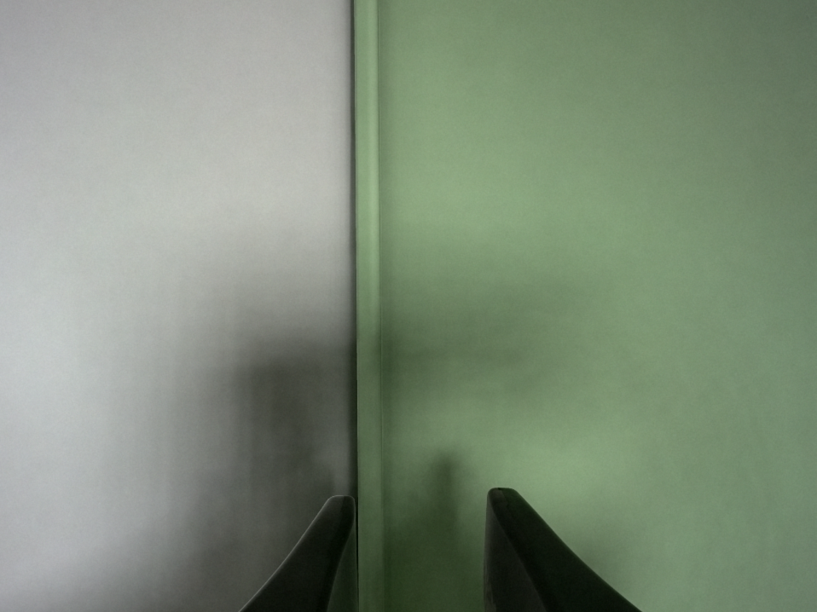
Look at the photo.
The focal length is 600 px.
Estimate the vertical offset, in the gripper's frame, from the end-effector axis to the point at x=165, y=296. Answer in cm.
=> Up by 4.2 centimeters
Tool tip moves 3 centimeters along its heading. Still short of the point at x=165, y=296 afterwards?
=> No
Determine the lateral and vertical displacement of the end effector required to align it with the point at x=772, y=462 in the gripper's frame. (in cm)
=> Right by 12.5 centimeters / down by 3.2 centimeters
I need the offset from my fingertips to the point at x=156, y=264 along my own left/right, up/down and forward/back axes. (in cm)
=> Left by 5.4 centimeters / up by 4.9 centimeters / forward by 2.1 centimeters
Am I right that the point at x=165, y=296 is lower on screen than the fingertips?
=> No
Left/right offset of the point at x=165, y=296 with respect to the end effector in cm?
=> Left by 5.2 centimeters
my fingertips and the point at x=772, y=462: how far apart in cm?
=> 15.5 centimeters
